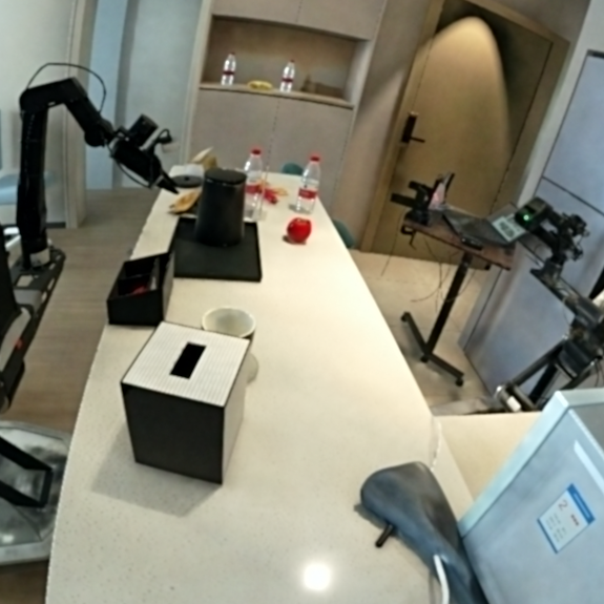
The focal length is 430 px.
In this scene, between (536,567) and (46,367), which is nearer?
(536,567)

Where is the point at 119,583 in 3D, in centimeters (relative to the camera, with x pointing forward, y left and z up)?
(38.9, 22.3, -31.1)

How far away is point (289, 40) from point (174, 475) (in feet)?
8.98

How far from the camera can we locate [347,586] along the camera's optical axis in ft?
1.42

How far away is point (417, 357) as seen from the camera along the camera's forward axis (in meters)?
2.34

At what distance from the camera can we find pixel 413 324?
2492 mm

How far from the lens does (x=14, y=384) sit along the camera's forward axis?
0.81 metres

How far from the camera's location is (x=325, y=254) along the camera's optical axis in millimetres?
1214

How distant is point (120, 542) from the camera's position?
0.43 m

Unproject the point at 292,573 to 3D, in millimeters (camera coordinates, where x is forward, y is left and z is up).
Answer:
(441, 17, -321)

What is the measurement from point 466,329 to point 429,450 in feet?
6.48

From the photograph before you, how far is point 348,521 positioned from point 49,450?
1.10m

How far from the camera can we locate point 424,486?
0.51 meters

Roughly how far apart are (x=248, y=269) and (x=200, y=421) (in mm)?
619

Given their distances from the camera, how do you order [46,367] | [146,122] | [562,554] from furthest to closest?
[46,367]
[146,122]
[562,554]

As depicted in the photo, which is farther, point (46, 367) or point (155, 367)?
point (46, 367)

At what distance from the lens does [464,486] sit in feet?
1.94
